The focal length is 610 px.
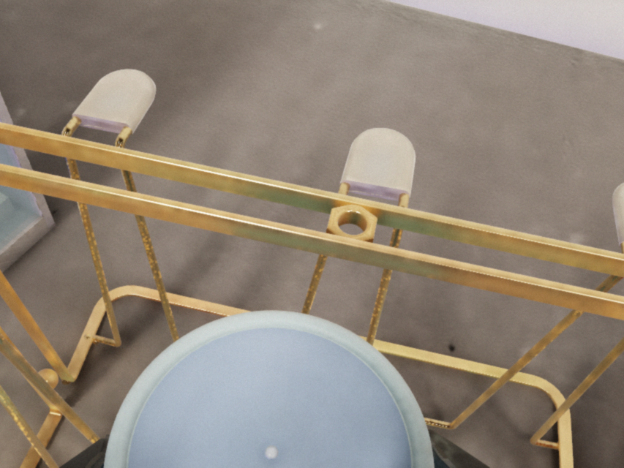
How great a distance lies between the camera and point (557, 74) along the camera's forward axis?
0.442 m

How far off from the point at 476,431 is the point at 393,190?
15.4cm

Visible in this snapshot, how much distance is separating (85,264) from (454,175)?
0.714 feet

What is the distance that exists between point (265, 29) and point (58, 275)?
0.791 feet

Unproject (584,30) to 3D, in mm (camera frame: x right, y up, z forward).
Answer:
(202, 151, 456)

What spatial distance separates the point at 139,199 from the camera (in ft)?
0.408

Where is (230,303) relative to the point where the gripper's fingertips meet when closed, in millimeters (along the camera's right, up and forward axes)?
(-32, 13, 176)

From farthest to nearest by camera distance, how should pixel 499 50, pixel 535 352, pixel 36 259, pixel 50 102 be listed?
pixel 499 50
pixel 50 102
pixel 36 259
pixel 535 352

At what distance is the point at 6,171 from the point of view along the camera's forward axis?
0.127 metres

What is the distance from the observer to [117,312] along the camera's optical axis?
300mm

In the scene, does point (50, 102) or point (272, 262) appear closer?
point (272, 262)

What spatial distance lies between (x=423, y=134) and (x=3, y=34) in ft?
0.983

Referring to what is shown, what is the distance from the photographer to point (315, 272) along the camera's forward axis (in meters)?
0.197

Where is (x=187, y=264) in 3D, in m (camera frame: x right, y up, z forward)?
(-0.065, -0.016, 0.320)

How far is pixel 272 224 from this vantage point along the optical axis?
12.2cm

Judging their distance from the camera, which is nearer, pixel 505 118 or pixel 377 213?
pixel 377 213

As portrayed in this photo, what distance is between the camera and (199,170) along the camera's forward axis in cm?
13.1

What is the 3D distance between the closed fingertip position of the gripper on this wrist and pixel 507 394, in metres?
0.189

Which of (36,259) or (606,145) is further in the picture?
(606,145)

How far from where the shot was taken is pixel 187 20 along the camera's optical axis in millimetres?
451

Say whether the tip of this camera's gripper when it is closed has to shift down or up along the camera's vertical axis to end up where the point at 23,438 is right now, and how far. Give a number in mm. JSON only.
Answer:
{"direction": "down", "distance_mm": 39}

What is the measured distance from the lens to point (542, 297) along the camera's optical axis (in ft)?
0.395

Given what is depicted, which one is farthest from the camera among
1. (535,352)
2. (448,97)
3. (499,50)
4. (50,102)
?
(499,50)

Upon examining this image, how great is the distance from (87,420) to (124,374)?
0.082ft

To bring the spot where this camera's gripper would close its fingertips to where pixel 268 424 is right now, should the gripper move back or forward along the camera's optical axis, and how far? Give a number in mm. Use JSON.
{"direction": "back", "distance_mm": 24}

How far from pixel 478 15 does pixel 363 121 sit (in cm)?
15.5

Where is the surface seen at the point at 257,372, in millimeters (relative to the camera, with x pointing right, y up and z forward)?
(-10, -26, 113)
